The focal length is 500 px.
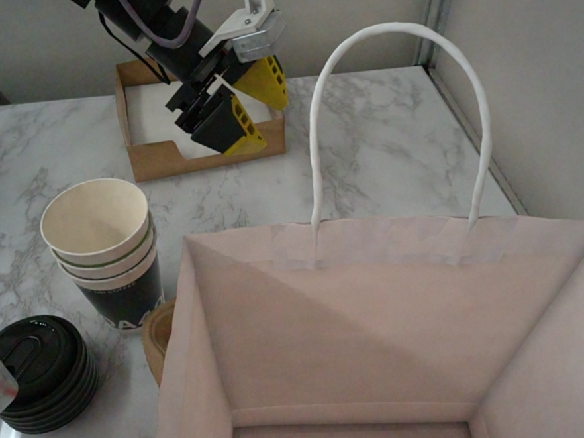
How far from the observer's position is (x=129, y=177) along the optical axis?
659 mm

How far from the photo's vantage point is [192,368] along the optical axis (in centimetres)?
24.2

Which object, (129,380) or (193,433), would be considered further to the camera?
(129,380)

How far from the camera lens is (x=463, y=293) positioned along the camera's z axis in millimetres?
302

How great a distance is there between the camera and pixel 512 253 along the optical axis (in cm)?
27.0

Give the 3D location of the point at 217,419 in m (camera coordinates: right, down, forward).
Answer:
(-0.054, 0.145, 0.360)

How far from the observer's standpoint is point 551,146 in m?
0.592

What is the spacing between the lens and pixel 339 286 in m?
0.292

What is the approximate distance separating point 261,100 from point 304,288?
0.317 meters

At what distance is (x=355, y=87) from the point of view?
0.803 metres

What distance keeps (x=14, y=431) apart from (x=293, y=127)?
0.503 metres

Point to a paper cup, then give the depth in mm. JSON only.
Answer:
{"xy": [74, 227], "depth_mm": 453}

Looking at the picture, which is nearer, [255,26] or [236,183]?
[255,26]

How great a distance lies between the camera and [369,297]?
30.3 centimetres

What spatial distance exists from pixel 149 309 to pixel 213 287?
0.754 ft

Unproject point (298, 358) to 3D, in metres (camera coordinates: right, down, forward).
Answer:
(0.005, 0.098, 0.351)

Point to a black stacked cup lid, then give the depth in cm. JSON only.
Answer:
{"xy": [38, 431], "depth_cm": 43.1}

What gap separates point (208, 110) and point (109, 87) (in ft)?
1.538

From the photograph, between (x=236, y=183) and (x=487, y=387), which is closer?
(x=487, y=387)
